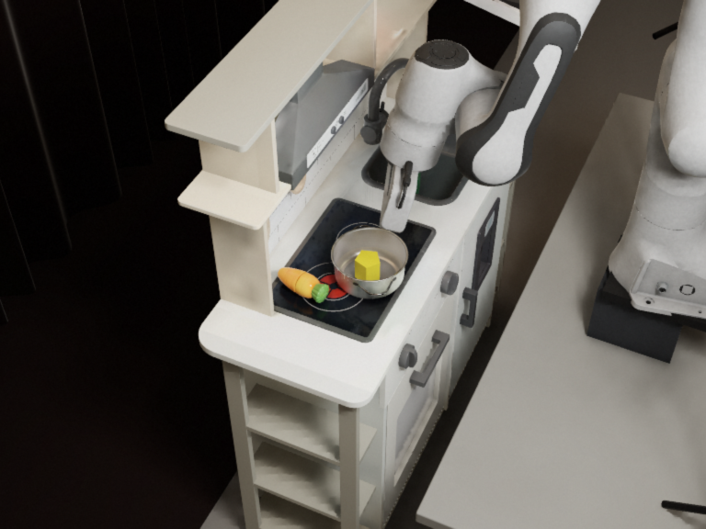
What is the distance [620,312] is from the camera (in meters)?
1.680

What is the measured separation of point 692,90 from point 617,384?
1.739 feet

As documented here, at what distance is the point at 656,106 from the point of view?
4.940 feet

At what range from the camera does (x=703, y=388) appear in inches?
65.92

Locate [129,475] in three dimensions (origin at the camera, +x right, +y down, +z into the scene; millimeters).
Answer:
(-438, 413, 2070)

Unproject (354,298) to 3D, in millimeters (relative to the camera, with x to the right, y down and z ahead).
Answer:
(2, 54, 1648)

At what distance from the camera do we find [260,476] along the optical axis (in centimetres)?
184.2

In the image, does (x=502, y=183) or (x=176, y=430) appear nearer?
(x=502, y=183)

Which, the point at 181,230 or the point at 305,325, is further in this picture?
the point at 181,230

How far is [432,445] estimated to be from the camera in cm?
212.3

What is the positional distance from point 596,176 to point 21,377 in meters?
1.259

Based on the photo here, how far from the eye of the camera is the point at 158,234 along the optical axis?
8.353 ft

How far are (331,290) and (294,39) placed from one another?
0.412 metres

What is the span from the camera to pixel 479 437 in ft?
5.279

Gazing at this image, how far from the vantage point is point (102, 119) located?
245.9 centimetres

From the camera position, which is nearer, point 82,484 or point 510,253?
point 82,484

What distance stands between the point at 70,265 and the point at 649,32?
6.043ft
